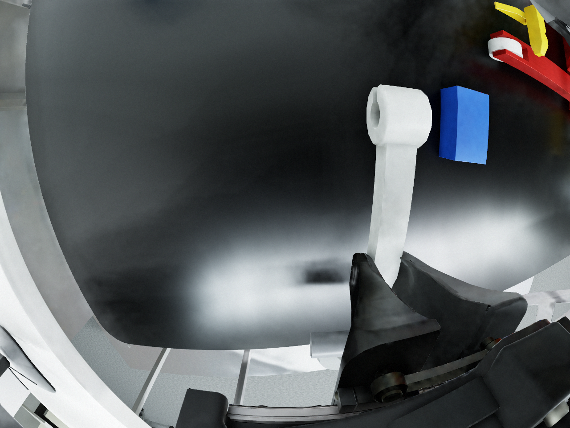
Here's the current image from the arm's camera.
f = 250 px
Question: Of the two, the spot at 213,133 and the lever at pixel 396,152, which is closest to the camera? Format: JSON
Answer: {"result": "lever at pixel 396,152"}

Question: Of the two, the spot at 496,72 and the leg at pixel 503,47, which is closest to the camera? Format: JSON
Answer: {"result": "leg at pixel 503,47"}

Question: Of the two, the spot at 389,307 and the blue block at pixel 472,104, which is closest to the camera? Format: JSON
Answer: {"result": "spot at 389,307"}

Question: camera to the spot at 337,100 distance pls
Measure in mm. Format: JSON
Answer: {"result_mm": 129}

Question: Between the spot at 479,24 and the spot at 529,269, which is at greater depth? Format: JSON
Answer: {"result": "spot at 529,269"}

